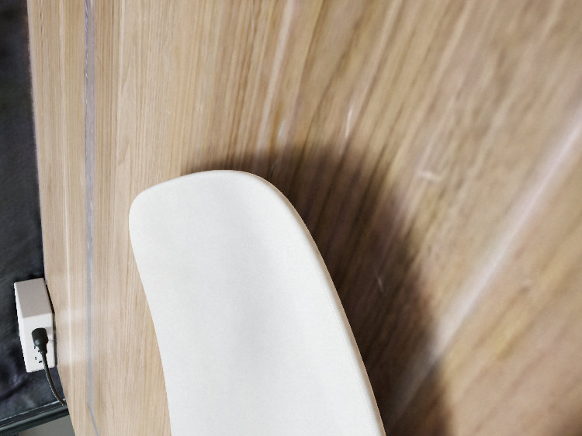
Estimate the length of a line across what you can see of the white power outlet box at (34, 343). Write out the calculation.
True size ≈ 5.2 cm
Edge pixels: (21, 345), (57, 341)
Size in pixels = √((57 - 21)² + (345 - 341)²) = 36 px
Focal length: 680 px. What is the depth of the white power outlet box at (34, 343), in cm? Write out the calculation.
Depth = focal length × true size / size in pixels = 680 × 5.2 / 36 = 98.2 cm
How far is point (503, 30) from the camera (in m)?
0.137
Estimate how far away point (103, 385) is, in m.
0.687
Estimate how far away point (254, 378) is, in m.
0.280
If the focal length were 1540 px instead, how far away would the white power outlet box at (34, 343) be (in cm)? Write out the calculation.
Depth = focal length × true size / size in pixels = 1540 × 5.2 / 36 = 222.4 cm
